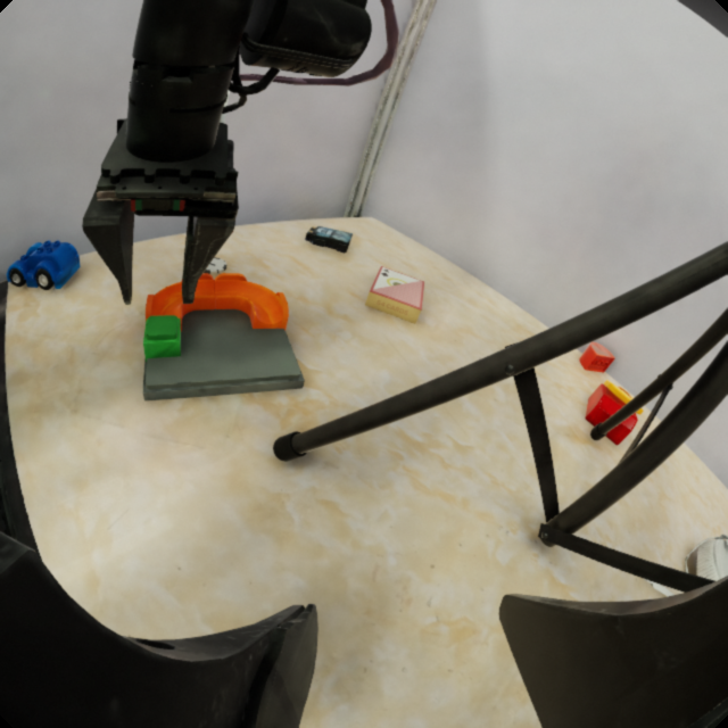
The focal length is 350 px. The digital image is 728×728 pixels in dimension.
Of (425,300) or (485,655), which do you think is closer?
(485,655)

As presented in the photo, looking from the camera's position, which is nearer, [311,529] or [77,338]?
[311,529]

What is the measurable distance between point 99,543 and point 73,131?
467 millimetres

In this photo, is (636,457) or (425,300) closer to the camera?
(636,457)

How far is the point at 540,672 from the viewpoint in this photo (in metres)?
0.064

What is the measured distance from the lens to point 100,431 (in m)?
0.190

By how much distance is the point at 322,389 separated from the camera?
0.949 ft

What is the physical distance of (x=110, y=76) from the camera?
24.7 cm

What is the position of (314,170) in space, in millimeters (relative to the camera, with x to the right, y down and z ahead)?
(-99, -386, 616)

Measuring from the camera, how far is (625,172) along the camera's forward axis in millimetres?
383

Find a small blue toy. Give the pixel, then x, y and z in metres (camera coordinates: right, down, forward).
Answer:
(44, 258), at (-0.346, -0.114, 0.253)

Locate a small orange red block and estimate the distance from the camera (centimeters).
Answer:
(594, 357), 46.9 centimeters

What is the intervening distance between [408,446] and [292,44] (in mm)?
281

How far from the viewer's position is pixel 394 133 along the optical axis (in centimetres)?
63.2

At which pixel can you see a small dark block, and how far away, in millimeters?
[315,233], 516 millimeters

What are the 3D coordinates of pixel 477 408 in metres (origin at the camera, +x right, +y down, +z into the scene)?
(0.112, 0.044, 0.330)

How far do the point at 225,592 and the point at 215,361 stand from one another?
16.9 centimetres

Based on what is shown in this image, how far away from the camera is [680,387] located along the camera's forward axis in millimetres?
420

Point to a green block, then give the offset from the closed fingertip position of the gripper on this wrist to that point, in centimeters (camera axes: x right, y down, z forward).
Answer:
[165,346], offset (-16.8, -9.4, 14.0)

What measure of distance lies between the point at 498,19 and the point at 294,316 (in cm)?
67.5

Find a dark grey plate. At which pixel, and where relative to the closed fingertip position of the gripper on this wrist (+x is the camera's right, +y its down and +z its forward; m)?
(215, 338), offset (-0.142, -0.102, 0.180)

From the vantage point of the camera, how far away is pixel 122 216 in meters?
0.151

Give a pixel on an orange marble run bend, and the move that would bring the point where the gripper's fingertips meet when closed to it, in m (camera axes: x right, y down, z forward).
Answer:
(263,307), offset (-0.113, -0.134, 0.225)
